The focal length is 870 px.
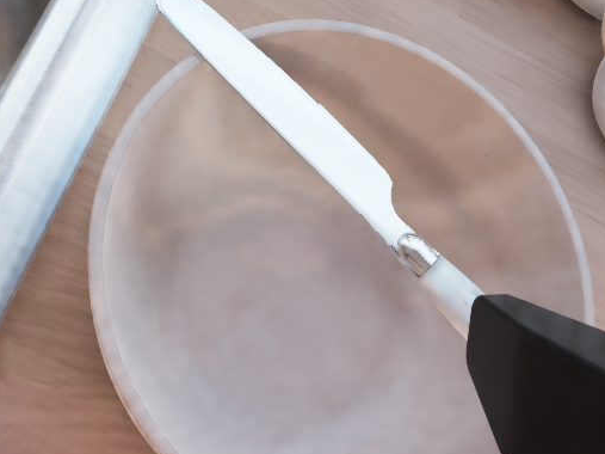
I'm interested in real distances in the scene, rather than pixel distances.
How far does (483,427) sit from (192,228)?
142 mm

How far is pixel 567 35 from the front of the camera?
19.85 inches

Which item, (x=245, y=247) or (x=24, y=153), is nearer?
(x=24, y=153)

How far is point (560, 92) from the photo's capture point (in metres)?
0.490

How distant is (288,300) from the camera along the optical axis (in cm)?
38.5

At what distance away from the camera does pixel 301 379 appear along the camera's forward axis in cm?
37.6

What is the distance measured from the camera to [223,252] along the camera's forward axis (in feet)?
1.242

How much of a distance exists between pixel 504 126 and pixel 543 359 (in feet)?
0.887

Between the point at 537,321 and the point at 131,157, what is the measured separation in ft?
0.736

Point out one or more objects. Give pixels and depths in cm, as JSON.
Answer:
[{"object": "knife", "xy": [235, 55], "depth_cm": 31.3}]

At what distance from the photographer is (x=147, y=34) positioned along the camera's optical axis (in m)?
0.402

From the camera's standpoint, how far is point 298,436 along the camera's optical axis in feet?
1.193

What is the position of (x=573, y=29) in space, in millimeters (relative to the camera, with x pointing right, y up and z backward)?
(149, 110, -507)

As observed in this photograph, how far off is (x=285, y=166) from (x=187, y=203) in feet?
0.163

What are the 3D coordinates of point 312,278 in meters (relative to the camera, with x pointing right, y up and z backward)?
(0.004, -0.023, -0.392)

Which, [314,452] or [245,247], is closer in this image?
[314,452]

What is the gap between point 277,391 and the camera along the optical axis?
1.214ft
